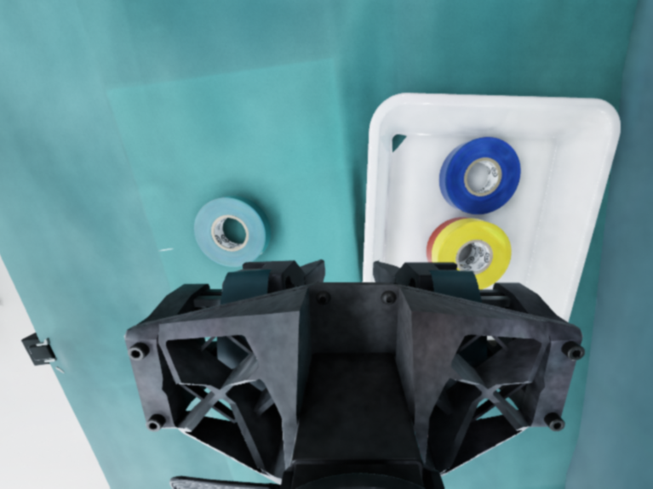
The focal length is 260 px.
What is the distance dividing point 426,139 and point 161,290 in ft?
1.179

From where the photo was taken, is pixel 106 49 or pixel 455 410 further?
pixel 106 49

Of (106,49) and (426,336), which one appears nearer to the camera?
(426,336)

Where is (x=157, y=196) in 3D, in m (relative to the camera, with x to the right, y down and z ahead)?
(-0.174, -0.051, 0.288)

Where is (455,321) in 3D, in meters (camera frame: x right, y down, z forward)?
(0.037, 0.021, 0.068)

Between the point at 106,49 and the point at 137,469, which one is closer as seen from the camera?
the point at 106,49

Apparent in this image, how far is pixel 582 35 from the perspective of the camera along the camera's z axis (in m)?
0.225

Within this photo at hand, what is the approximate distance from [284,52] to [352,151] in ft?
0.350

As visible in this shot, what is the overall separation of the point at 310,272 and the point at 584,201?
28.0 centimetres

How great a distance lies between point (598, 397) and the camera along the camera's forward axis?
0.314m

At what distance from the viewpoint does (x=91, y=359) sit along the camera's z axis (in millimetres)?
376

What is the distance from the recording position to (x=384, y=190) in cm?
26.4

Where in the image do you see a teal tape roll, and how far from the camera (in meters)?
(208, 216), 0.268 meters

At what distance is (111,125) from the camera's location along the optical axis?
0.956 feet

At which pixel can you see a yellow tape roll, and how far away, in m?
(443, 245), 0.248 m

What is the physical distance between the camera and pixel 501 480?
379mm

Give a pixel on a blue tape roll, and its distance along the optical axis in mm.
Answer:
[498,190], 248 mm

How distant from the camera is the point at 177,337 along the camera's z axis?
0.277 ft

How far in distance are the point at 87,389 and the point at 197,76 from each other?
43.9cm

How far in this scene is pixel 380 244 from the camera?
27.9 cm
